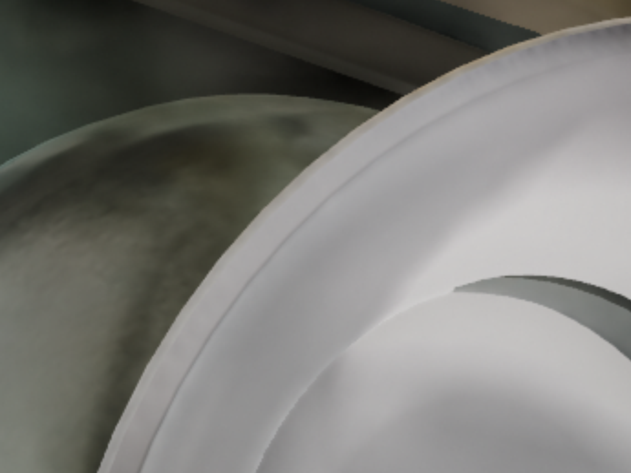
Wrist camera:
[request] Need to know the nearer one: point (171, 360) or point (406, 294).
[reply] point (171, 360)
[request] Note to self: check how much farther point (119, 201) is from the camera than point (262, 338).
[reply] approximately 4.4 cm
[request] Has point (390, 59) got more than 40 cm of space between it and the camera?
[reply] no
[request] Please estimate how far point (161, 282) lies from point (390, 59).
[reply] approximately 11.4 cm
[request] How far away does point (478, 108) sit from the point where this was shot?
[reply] approximately 13.1 cm
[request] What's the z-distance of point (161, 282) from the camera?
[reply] approximately 17.8 cm
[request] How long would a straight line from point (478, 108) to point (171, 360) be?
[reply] approximately 3.4 cm
